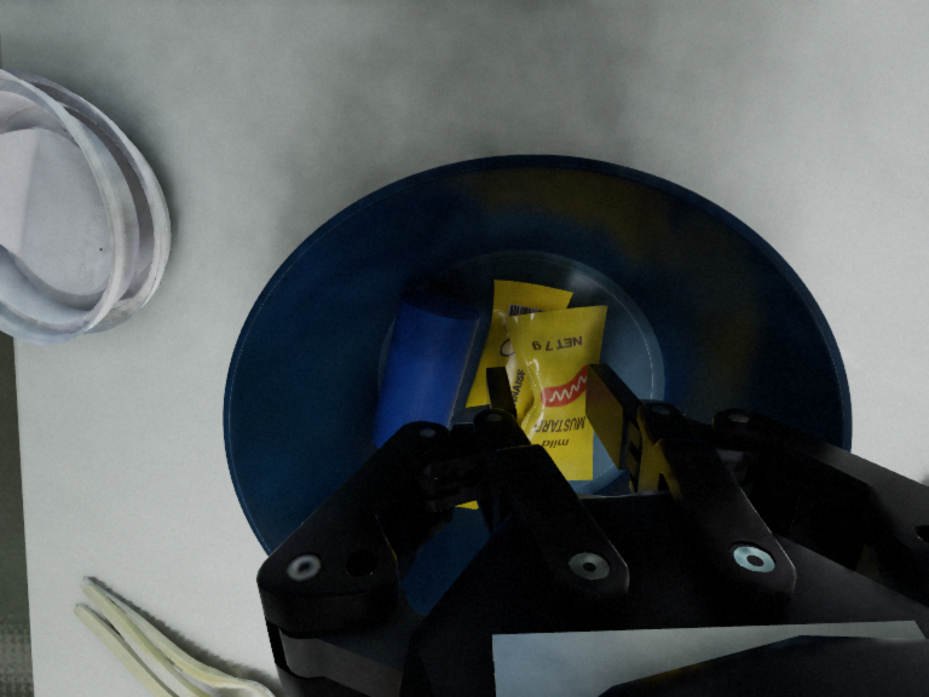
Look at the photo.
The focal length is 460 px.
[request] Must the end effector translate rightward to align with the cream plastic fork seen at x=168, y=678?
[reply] no
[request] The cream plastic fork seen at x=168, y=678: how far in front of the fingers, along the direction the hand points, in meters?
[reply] 0.03 meters
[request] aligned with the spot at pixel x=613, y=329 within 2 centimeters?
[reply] no
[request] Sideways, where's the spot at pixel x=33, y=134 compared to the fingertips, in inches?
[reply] left 7 inches
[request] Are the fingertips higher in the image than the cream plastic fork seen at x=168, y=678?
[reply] yes
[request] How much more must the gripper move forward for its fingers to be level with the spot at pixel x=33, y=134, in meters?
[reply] 0.03 meters
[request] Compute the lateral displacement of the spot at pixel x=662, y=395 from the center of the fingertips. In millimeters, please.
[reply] right 49 millimeters
